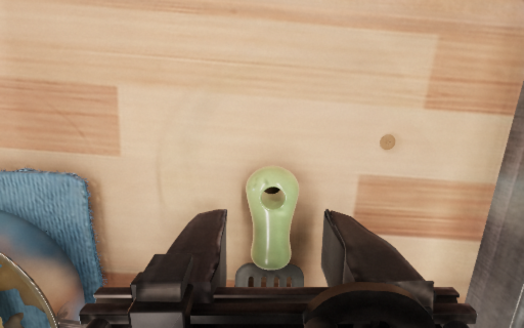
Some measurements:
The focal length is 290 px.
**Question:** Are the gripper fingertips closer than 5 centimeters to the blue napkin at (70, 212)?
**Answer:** no

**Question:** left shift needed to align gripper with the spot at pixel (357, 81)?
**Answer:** no

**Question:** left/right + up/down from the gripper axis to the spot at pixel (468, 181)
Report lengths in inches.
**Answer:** Shift 3.6 inches right and 0.6 inches up.

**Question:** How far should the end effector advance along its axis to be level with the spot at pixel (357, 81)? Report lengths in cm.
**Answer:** 2.1 centimeters from the fingertips.

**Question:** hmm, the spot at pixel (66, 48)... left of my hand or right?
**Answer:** Left!

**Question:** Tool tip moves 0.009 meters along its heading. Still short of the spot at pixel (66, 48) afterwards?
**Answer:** yes

